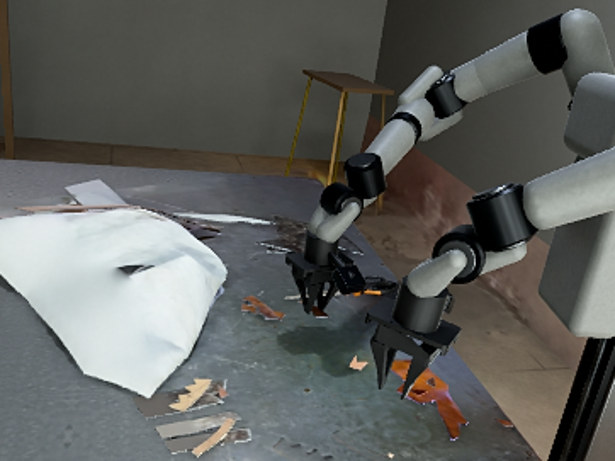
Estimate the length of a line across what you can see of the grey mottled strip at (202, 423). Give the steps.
Actual size ≈ 11.0 cm
Edge pixels: (158, 433), (239, 416)
Apparent size = sqrt((239 - 158)^2 + (433 - 416)^2) = 83 px
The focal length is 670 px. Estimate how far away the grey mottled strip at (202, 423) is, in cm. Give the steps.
Distance = focal length * actual size / apparent size = 670 * 11.0 / 83 = 88.8 cm
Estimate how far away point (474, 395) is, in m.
1.083
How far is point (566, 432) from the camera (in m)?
1.344
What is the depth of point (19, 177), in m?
1.646
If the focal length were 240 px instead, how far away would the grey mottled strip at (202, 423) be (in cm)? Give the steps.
Distance = focal length * actual size / apparent size = 240 * 11.0 / 83 = 31.8 cm
